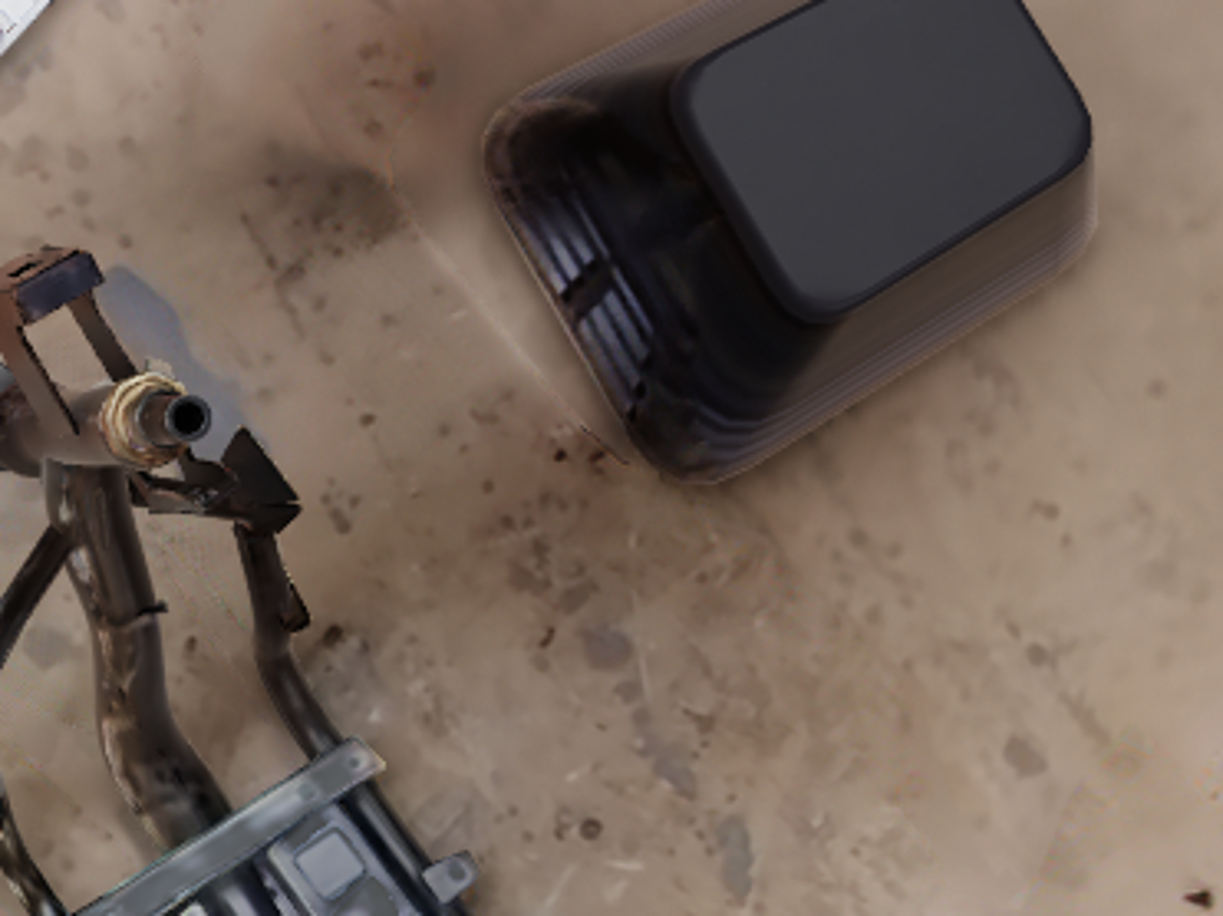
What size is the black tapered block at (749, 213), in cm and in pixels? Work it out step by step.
Actual span: about 35.9 cm
Endpoints: (560, 323), (1048, 42)
Apparent span = sqrt((1048 - 560)^2 + (323 - 42)^2) = 563 px
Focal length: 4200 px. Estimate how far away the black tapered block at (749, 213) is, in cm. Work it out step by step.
Distance from the camera = focal length * actual span / apparent span = 4200 * 35.9 / 563 = 267.8 cm
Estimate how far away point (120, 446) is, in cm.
206.3
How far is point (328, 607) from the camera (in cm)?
260.7
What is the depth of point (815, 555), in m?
2.628
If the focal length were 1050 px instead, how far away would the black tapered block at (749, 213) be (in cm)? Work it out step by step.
Distance from the camera = focal length * actual span / apparent span = 1050 * 35.9 / 563 = 67.0 cm
